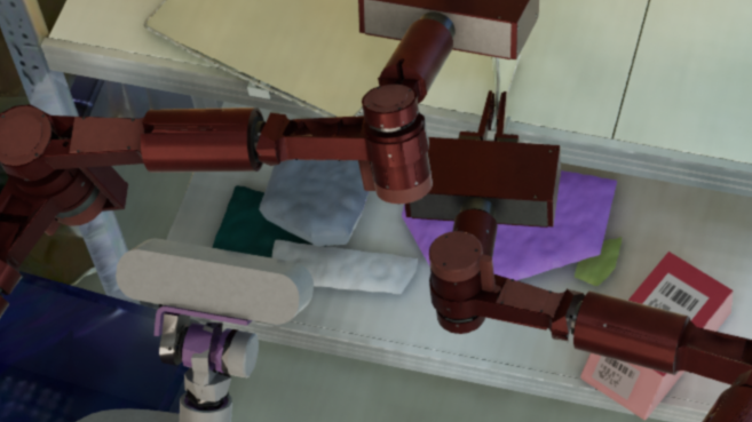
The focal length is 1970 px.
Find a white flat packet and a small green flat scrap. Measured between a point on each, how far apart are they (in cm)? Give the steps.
White flat packet: at (392, 279), depth ≈ 281.5 cm
Small green flat scrap: at (608, 255), depth ≈ 283.7 cm
Offset in the image plane ≈ 31.2 cm
Depth offset = 283.7 - 281.5 = 2.2 cm
Straight-line distance = sqrt(offset in the image plane^2 + depth offset^2) = sqrt(31.2^2 + 2.2^2) = 31.3 cm
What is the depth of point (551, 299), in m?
1.962
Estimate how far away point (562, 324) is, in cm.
194.0
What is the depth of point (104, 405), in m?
3.026
